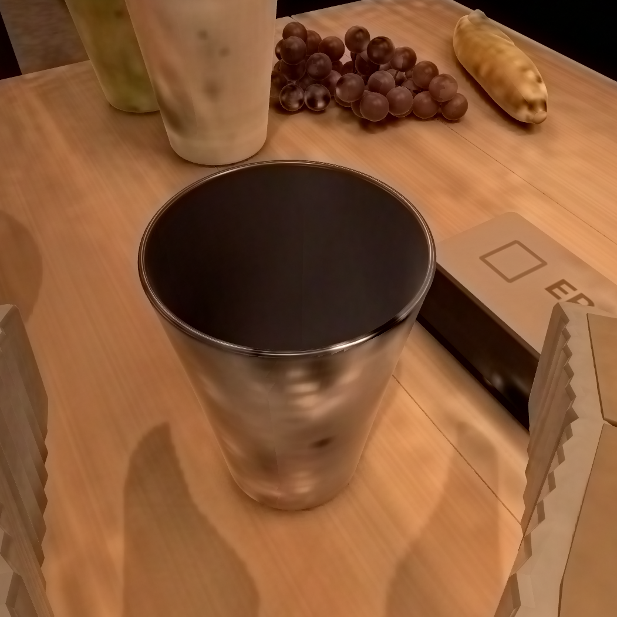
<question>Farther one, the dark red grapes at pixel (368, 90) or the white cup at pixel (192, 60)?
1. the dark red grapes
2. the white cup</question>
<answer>1.</answer>
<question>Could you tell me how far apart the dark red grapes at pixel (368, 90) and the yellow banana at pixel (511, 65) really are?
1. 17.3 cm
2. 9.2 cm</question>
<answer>2.</answer>
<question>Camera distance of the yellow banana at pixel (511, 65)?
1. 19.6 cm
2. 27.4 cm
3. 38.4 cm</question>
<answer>3.</answer>
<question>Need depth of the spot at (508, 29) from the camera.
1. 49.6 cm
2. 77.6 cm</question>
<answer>1.</answer>
